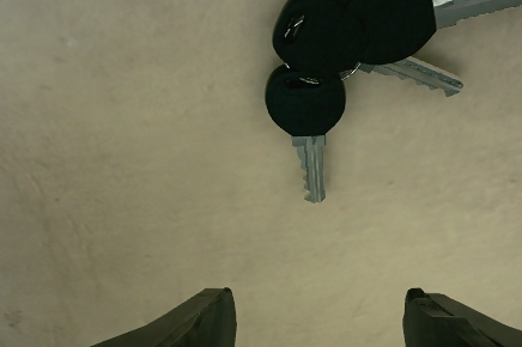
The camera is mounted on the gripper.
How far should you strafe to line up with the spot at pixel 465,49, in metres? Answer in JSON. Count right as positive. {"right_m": 0.040}
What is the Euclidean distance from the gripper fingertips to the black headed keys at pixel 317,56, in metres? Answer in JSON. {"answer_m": 0.062}
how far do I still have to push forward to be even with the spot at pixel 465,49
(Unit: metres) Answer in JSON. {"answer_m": 0.066}
